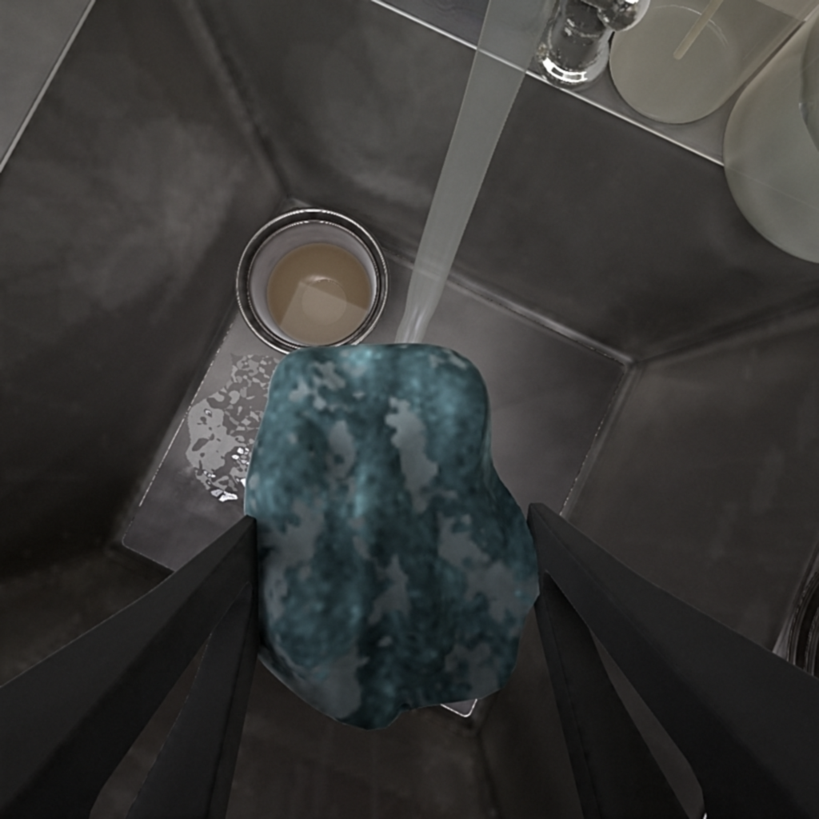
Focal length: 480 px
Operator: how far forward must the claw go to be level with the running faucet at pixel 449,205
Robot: 7.1 cm
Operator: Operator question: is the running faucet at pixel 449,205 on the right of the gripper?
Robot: Yes
